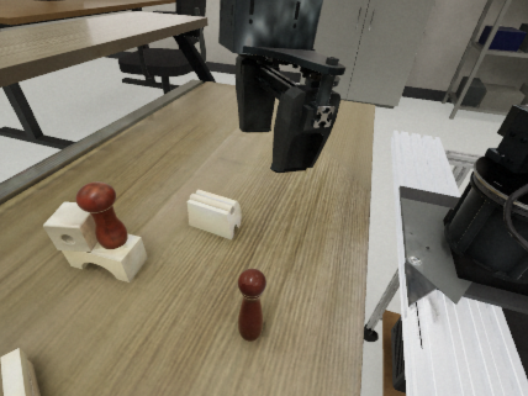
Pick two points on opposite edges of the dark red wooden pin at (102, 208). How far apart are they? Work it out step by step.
Actual span ~ 5.9 cm
Endpoints: (88, 183), (122, 245)
Apparent span = sqrt((122 - 88)**2 + (245 - 183)**2) = 71 px
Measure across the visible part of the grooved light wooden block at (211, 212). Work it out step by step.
Actual span ~ 5.7 cm
Endpoints: (187, 205), (240, 222)
Apparent span = sqrt((240 - 187)**2 + (222 - 205)**2) = 56 px
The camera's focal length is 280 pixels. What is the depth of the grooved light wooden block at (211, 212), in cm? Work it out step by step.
Depth = focal length * actual span / apparent span = 280 * 5.7 / 56 = 28.5 cm
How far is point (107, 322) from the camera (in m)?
0.22
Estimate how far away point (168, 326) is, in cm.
22.3
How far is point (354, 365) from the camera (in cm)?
20.5
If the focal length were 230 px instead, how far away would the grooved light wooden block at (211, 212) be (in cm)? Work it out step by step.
Depth = focal length * actual span / apparent span = 230 * 5.7 / 56 = 23.4 cm
